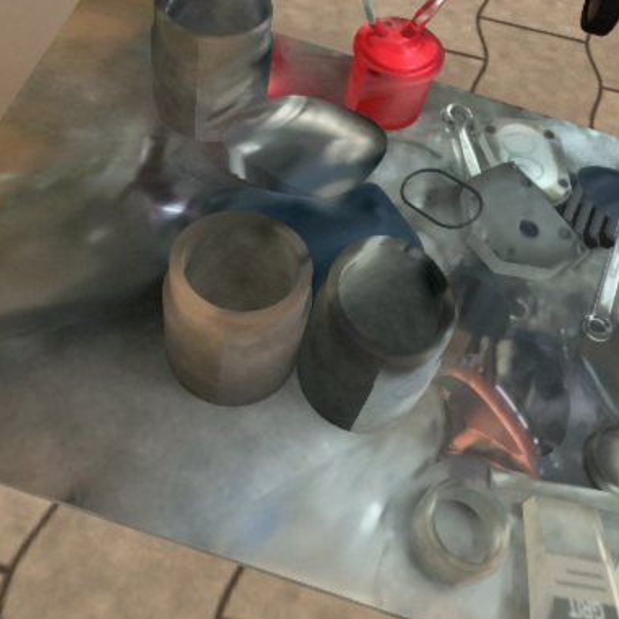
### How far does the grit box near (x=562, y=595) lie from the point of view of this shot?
20.9 inches

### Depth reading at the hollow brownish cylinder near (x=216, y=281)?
24.5 inches

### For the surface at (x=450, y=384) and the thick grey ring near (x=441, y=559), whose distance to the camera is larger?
the surface at (x=450, y=384)

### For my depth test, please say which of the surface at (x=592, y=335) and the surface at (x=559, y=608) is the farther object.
the surface at (x=592, y=335)

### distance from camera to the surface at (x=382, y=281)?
23.9 inches

